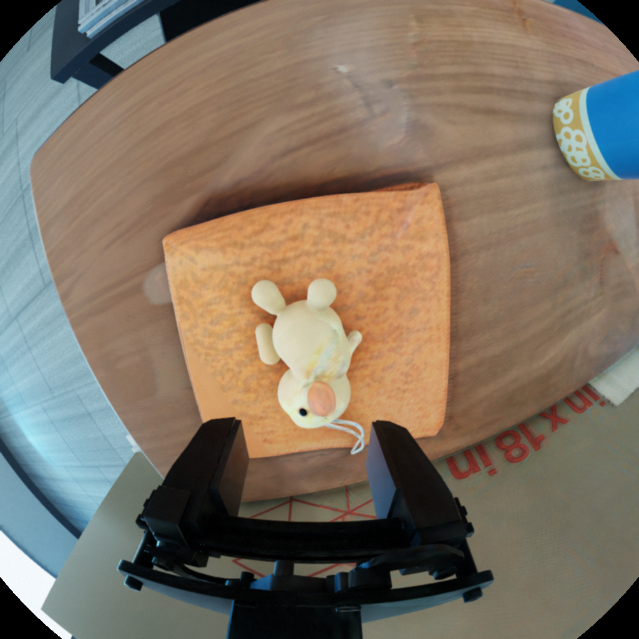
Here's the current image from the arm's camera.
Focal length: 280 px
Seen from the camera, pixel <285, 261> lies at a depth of 130 mm.
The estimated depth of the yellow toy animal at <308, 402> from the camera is 116 mm.
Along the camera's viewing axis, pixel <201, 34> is 94 mm out.
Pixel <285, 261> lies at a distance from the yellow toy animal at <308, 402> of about 65 mm.
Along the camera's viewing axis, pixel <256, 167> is 123 mm out.
